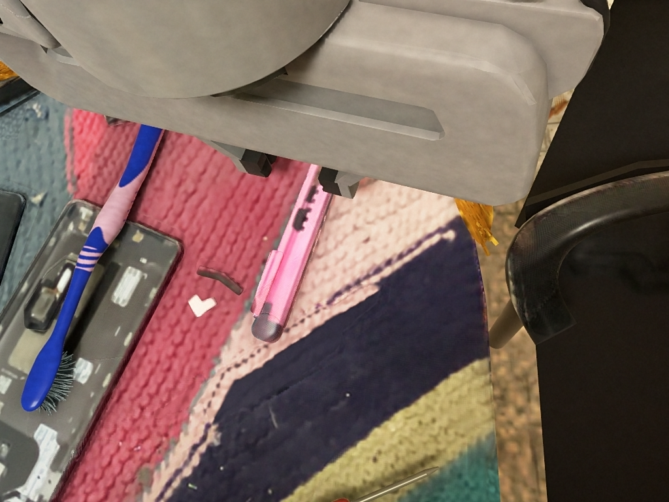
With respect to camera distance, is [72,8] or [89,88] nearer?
[72,8]

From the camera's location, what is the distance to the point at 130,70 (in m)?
0.120

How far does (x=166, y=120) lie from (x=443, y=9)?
0.398 ft

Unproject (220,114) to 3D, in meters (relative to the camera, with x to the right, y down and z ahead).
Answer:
(-0.040, -0.048, 0.185)

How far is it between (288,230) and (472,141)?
0.137 meters

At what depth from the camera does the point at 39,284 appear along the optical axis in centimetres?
28.1

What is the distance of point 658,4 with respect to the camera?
1.494 feet

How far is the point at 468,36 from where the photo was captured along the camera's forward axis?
124 mm

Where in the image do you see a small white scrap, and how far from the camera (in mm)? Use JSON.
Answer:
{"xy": [208, 303], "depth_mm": 268}

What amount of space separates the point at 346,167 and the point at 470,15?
0.251ft

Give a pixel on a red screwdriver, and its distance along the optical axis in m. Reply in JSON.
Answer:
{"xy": [362, 499], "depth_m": 0.223}

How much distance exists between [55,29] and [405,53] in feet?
0.260

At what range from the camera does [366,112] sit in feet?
0.517

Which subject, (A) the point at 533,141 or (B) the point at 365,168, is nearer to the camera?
(A) the point at 533,141

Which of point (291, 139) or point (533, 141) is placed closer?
point (533, 141)

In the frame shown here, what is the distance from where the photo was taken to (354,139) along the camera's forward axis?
17.0 centimetres

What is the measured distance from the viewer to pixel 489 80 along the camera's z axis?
124mm

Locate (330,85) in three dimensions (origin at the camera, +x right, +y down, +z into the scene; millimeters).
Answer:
(-1, -46, 146)

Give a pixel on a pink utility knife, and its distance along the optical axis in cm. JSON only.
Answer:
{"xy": [276, 285], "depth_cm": 25.9}

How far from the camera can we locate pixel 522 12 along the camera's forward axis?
11.8 centimetres
